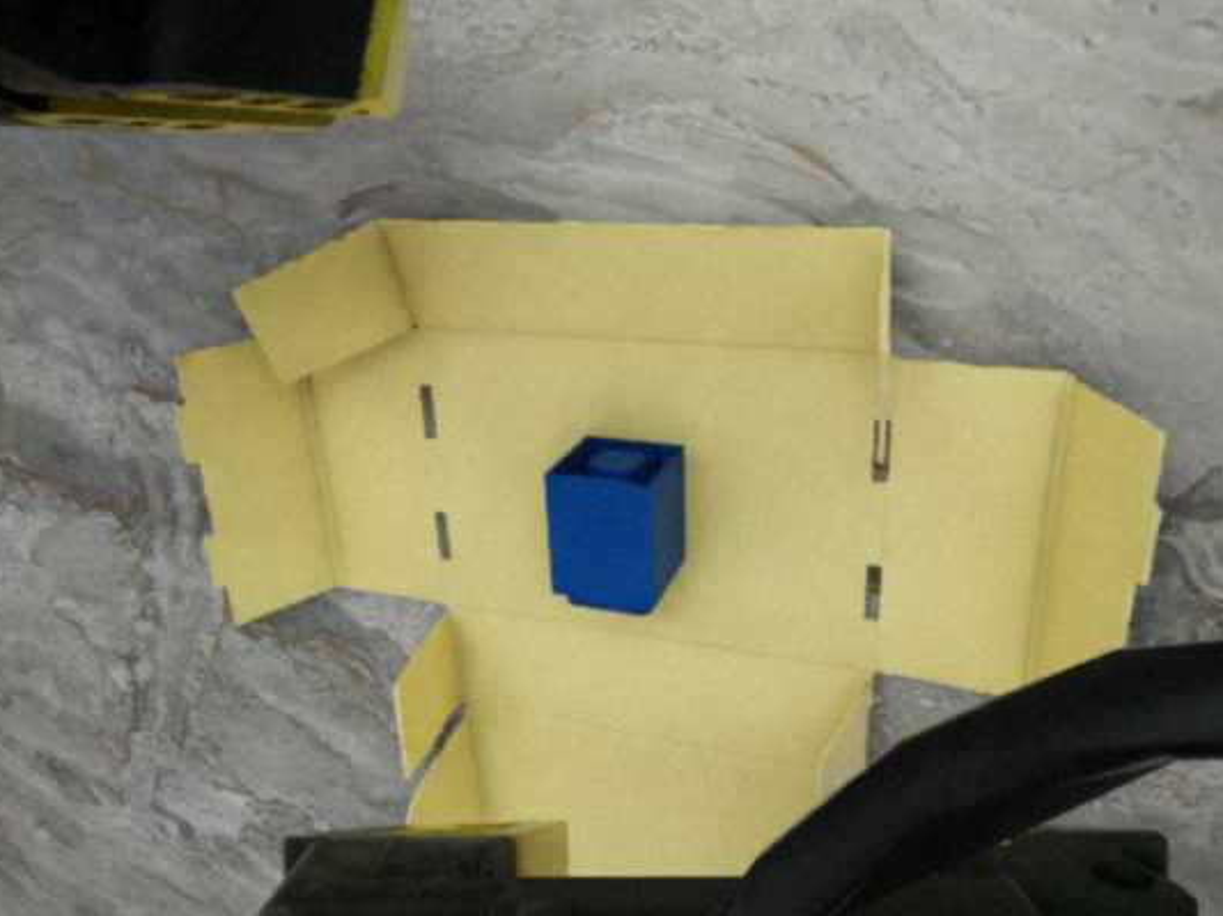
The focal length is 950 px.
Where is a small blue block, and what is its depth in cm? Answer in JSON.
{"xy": [613, 568], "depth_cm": 26.7}
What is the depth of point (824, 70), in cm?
23.4
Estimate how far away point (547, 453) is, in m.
0.298
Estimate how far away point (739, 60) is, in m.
0.240
